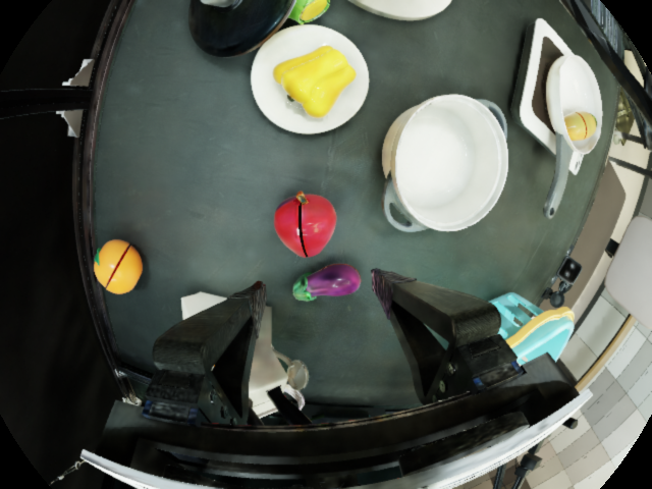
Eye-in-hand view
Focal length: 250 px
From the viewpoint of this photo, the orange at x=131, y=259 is 20.9 cm away.
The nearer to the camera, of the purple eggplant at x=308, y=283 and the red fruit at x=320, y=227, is the red fruit.
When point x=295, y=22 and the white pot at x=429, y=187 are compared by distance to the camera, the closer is point x=295, y=22.
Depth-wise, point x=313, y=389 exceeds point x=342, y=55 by 21.5 cm.
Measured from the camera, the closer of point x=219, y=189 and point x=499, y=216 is point x=219, y=189.
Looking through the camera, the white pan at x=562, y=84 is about 16.0 cm away.
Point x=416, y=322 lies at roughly 11.6 cm from the camera.
